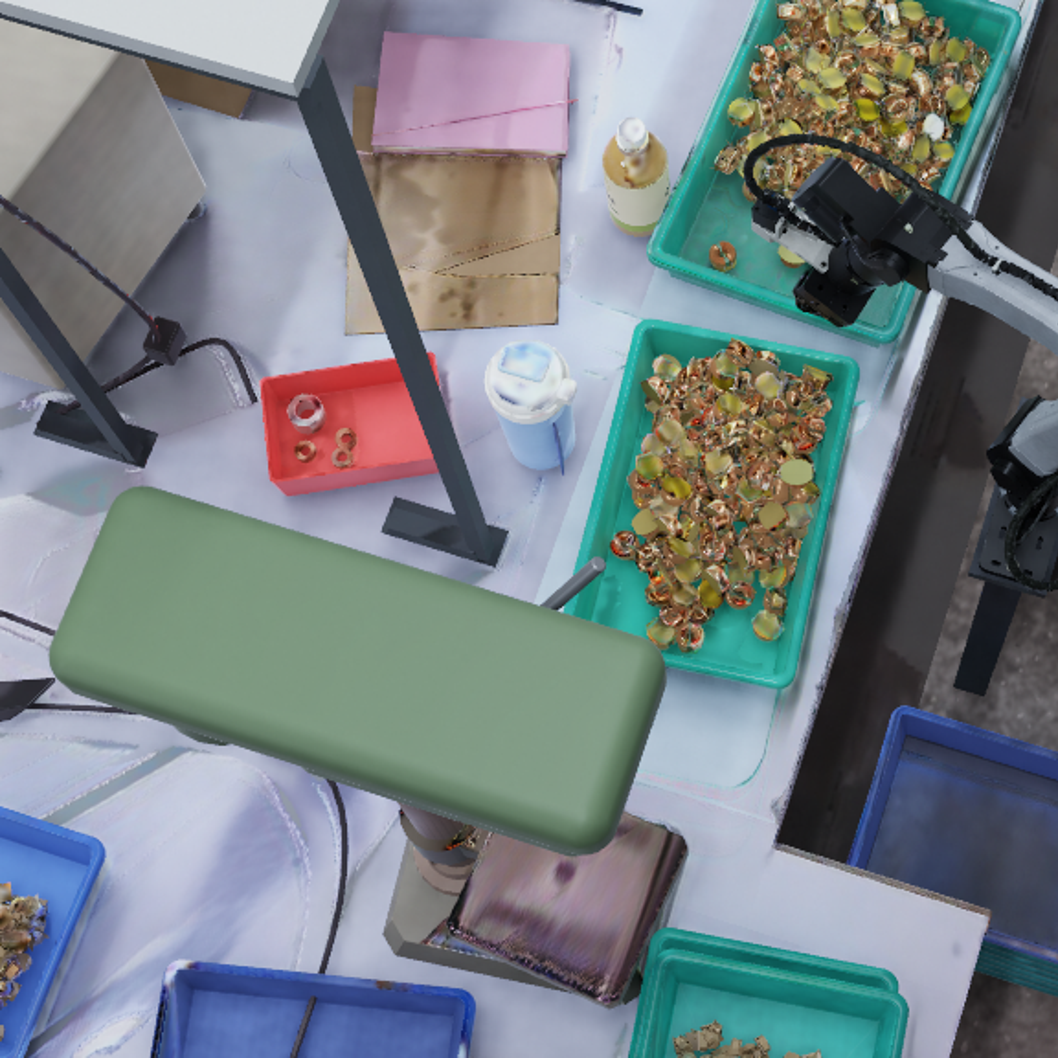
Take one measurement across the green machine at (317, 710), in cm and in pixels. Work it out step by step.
True size ≈ 42.6 cm
Edges: (51, 644), (629, 789)
Apparent size = √((629 - 51)² + (789 - 644)²) = 596 px
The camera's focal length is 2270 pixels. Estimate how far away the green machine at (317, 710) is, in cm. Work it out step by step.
Depth = focal length × true size / apparent size = 2270 × 42.6 / 596 = 162.3 cm
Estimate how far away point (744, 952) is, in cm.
223.2
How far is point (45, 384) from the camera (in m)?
2.463
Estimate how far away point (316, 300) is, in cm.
252.8
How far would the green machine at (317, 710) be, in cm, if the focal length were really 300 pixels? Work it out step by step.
Depth = focal length × true size / apparent size = 300 × 42.6 / 596 = 21.4 cm
